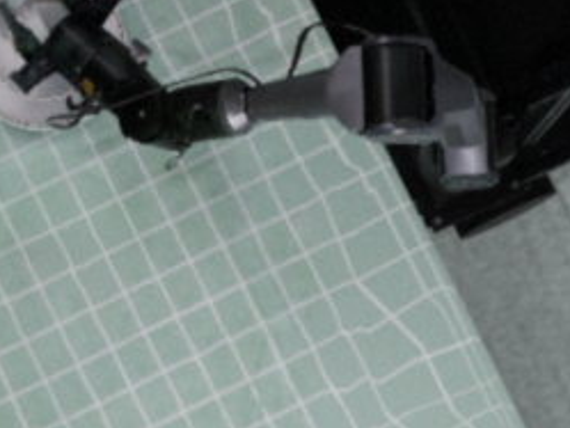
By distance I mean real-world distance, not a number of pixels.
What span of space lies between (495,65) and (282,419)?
1.527 ft

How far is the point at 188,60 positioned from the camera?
10.634 ft

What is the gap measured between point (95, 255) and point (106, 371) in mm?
126

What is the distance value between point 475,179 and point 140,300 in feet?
1.262

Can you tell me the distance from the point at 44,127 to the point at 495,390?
55.7 cm

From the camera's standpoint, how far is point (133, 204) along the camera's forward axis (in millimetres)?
3214

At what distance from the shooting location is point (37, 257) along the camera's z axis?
3196mm

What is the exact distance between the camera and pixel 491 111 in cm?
312.3

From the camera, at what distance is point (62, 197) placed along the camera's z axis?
3208 mm

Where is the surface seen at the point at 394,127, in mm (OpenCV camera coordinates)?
(103, -82, 2828)

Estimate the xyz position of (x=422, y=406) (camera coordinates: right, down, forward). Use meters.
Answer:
(0.146, 0.204, 3.205)

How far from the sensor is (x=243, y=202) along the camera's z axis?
3.219 m

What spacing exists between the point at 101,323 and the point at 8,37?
32.3 cm

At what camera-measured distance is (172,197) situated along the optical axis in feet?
10.559

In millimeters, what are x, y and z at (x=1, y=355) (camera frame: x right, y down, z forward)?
(-300, 150, 3176)

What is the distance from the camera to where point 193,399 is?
3185 millimetres

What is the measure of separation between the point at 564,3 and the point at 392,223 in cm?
32.6

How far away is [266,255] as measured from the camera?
126.58 inches
